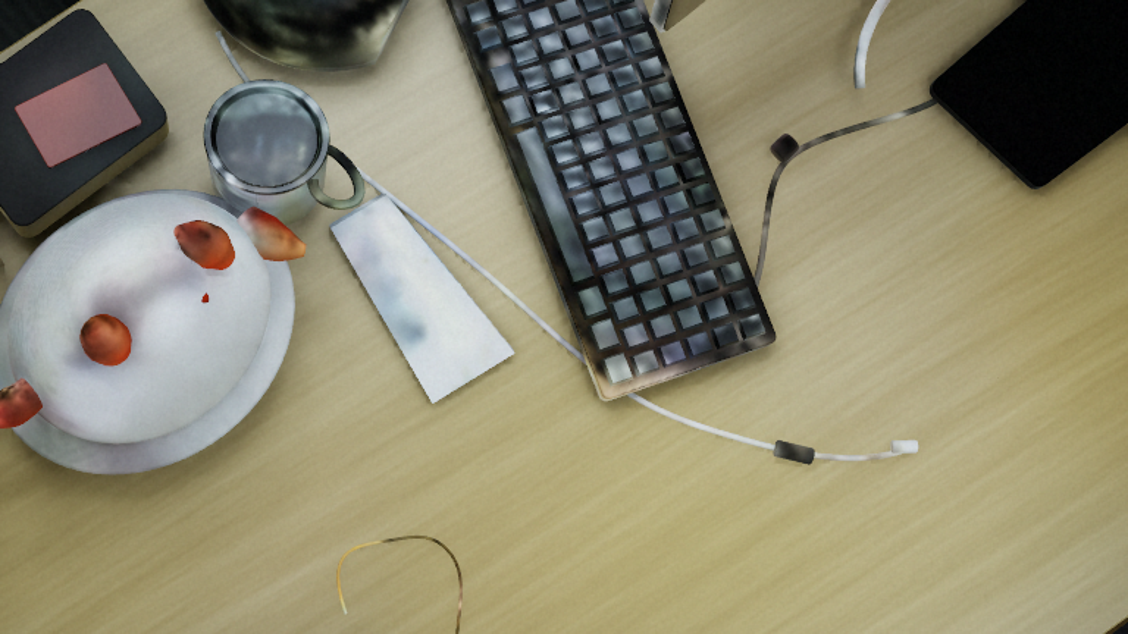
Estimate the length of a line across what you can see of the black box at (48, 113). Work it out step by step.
True size ≈ 10.5 cm
Opposite edges: (7, 58), (102, 186)
Apparent size = √((102 − 7)² + (186 − 58)²) = 159 px
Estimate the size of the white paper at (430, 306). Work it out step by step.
True size ≈ 14.2 cm
Opposite edges: (366, 202), (474, 378)
Apparent size = √((474 − 366)² + (378 − 202)²) = 206 px
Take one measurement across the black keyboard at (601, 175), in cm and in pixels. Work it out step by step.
True size ≈ 13.1 cm
Opposite edges: (524, 205), (698, 138)
Apparent size = √((698 − 524)² + (205 − 138)²) = 186 px
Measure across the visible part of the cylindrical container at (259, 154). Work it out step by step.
True size ≈ 7.9 cm
Opposite edges: (210, 168), (330, 136)
Apparent size = √((330 − 210)² + (168 − 136)²) = 124 px
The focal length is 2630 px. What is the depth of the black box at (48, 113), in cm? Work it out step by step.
Distance from the camera = focal length × true size / apparent size = 2630 × 10.5 / 159 = 173.7 cm
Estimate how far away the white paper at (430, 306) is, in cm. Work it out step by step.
Distance from the camera = focal length × true size / apparent size = 2630 × 14.2 / 206 = 181.3 cm
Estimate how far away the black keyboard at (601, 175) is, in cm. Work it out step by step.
Distance from the camera = focal length × true size / apparent size = 2630 × 13.1 / 186 = 185.2 cm
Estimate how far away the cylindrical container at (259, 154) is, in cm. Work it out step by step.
Distance from the camera = focal length × true size / apparent size = 2630 × 7.9 / 124 = 167.6 cm
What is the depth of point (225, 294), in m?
1.616
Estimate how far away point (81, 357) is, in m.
1.590
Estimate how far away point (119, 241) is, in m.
1.587
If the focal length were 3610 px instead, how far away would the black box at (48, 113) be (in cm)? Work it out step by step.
Distance from the camera = focal length × true size / apparent size = 3610 × 10.5 / 159 = 238.4 cm
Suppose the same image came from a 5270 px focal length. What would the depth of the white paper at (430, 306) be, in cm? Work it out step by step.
Distance from the camera = focal length × true size / apparent size = 5270 × 14.2 / 206 = 363.3 cm
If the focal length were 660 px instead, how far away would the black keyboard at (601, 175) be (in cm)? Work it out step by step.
Distance from the camera = focal length × true size / apparent size = 660 × 13.1 / 186 = 46.5 cm
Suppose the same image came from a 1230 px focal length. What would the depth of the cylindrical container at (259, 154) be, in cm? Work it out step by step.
Distance from the camera = focal length × true size / apparent size = 1230 × 7.9 / 124 = 78.4 cm
